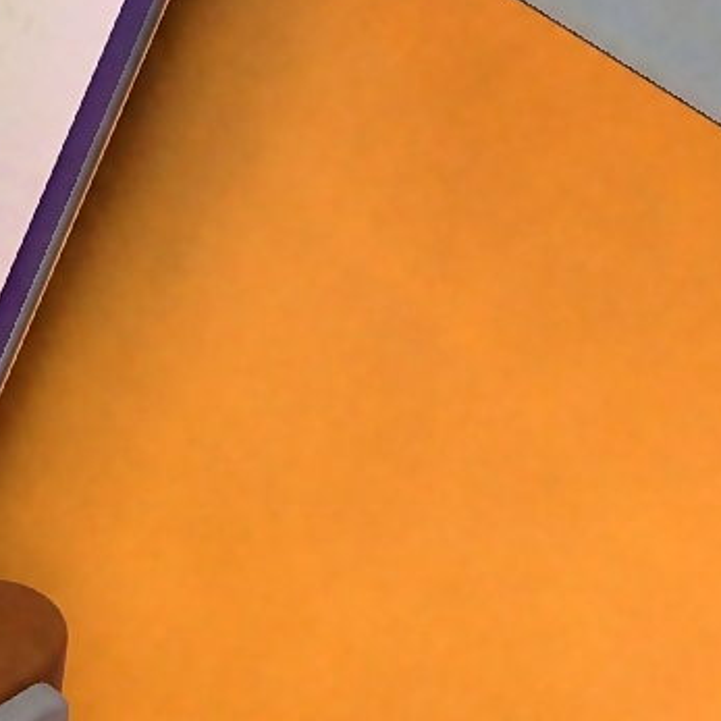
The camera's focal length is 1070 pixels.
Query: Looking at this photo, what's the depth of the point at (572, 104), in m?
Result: The camera is 0.15m from the point at (572, 104).
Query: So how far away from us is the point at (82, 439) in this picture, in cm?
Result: Depth: 15cm.
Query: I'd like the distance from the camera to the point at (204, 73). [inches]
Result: About 6in from the camera.
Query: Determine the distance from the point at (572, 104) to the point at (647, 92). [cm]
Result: Close to 1cm.
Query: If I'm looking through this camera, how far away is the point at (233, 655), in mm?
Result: Its depth is about 160mm.
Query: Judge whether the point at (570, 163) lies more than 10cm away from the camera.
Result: yes
